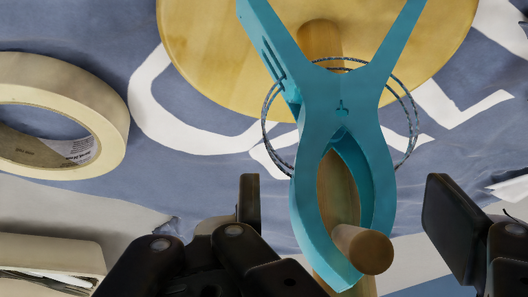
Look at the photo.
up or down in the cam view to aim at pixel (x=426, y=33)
up
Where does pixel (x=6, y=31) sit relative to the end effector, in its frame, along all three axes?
0.164 meters to the left / 0.046 meters up / 0.104 meters forward
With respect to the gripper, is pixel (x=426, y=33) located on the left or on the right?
right
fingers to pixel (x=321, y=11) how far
0.102 meters
